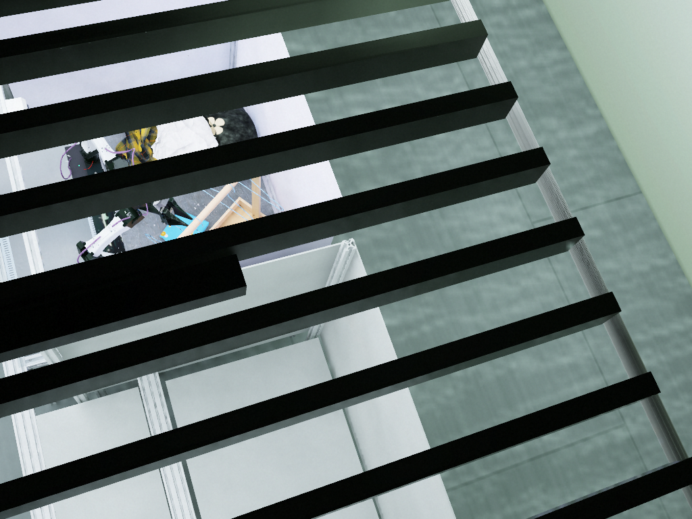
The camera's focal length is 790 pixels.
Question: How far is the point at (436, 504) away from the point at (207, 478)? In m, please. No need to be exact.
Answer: About 1.1 m.

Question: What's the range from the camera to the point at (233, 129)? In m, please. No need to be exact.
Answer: About 3.7 m.

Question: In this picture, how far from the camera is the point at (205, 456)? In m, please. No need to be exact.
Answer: About 3.3 m.

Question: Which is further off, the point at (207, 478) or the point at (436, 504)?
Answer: The point at (207, 478).

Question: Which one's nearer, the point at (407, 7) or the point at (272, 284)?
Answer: The point at (407, 7).

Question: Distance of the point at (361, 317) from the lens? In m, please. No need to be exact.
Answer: About 2.9 m.

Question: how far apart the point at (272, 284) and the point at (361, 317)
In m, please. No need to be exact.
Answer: About 0.4 m.

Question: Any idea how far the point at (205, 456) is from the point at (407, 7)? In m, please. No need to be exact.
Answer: About 2.2 m.

